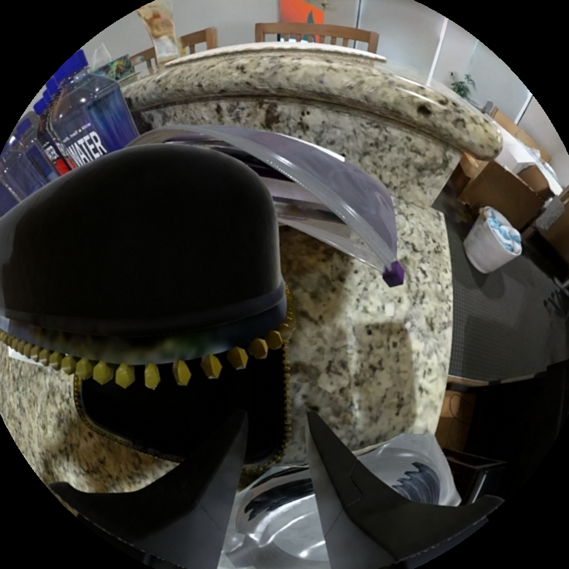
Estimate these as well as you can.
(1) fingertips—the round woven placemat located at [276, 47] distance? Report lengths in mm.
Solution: 306 mm
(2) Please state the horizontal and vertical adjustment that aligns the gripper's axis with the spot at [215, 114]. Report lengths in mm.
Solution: 64 mm left / 210 mm up
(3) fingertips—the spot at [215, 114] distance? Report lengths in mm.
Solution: 248 mm
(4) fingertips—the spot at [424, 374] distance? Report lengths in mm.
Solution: 106 mm
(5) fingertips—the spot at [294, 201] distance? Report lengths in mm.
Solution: 156 mm
